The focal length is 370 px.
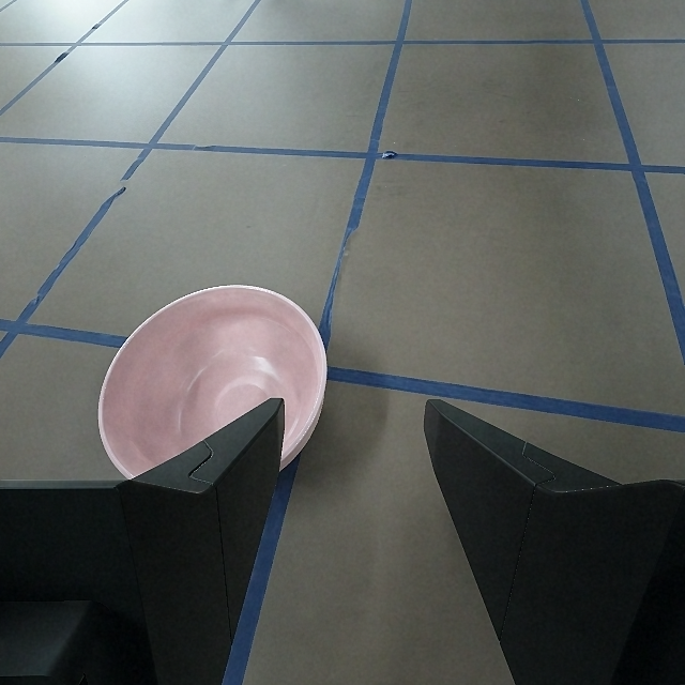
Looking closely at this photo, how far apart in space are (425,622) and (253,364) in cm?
17.4

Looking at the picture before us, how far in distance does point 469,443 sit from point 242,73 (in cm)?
56.0

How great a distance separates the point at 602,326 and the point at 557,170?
168mm

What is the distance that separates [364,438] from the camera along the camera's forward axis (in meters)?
0.228

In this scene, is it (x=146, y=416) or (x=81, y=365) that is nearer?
(x=146, y=416)

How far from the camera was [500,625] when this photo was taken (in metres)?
0.072

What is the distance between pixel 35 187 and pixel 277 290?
0.310m

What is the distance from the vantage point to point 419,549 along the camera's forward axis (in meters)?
0.197

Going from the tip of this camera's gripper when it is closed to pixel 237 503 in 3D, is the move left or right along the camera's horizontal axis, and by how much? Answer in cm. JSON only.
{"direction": "left", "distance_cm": 2.3}

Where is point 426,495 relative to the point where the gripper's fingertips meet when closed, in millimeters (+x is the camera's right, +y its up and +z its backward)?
(44, -64, -97)

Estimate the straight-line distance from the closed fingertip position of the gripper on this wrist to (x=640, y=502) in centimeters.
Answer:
7.6

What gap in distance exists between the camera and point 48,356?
27.7 centimetres

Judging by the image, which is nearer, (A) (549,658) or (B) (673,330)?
(A) (549,658)

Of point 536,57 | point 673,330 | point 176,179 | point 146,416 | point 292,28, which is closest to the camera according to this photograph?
point 146,416

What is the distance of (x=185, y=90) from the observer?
0.463m

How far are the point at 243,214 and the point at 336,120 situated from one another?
16.4 cm

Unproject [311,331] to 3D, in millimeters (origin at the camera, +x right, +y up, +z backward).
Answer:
(-17, 6, -203)

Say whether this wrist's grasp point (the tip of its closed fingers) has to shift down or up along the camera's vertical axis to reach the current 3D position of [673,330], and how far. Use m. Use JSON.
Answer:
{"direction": "up", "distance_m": 0.031}

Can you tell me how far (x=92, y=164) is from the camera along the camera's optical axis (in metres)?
0.399

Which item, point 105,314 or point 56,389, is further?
point 105,314

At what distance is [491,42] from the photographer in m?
0.463

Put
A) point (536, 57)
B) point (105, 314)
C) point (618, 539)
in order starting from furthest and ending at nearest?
point (536, 57) > point (105, 314) > point (618, 539)

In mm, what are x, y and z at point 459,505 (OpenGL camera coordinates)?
(28, -39, -87)

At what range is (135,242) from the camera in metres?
0.332

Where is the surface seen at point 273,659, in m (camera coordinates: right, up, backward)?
(-0.033, -0.154, -0.178)

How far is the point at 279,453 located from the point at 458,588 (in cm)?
14.8

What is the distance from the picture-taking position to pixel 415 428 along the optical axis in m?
0.229
